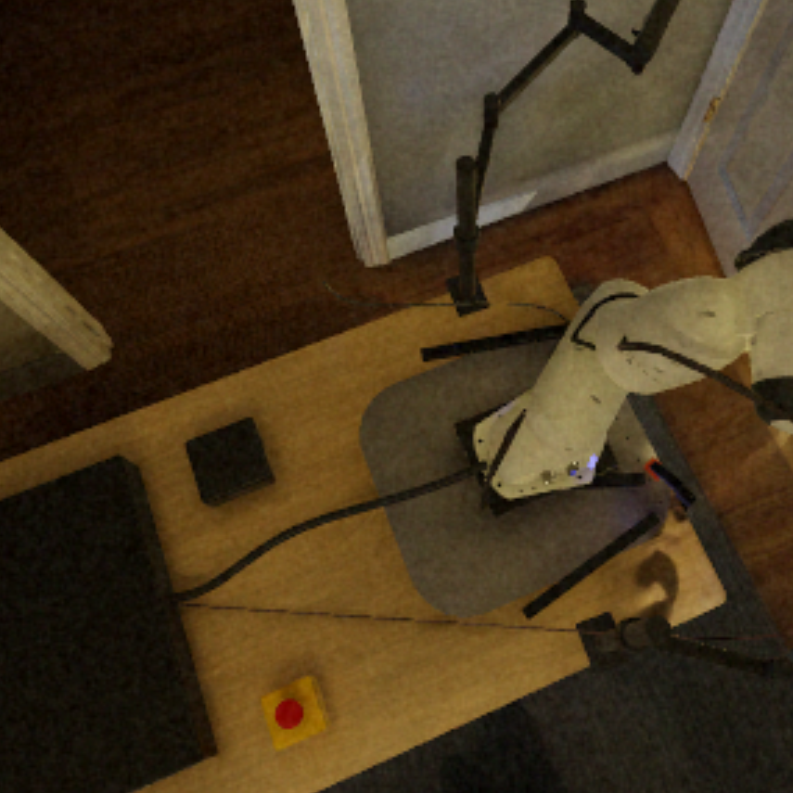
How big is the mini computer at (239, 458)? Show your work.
Real span ≈ 12.1 cm
Edges: (195, 475), (266, 449)
Span in the image = sqrt((266 - 195)^2 + (475 - 449)^2) = 76 px
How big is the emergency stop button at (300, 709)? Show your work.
Real span ≈ 8.5 cm
Edges: (267, 724), (322, 700)
Span in the image = sqrt((322 - 267)^2 + (724 - 700)^2) = 60 px
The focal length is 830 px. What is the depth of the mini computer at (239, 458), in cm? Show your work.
Depth = focal length * real span / span in the image = 830 * 12.1 / 76 = 132.1 cm
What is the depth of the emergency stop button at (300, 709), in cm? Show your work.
Depth = focal length * real span / span in the image = 830 * 8.5 / 60 = 117.6 cm
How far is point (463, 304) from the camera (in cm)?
146.4
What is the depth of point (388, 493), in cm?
140.3
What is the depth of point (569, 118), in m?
2.162
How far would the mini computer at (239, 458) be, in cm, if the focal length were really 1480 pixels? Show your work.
Depth = focal length * real span / span in the image = 1480 * 12.1 / 76 = 235.6 cm
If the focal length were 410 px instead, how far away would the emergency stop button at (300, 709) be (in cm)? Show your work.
Depth = focal length * real span / span in the image = 410 * 8.5 / 60 = 58.1 cm
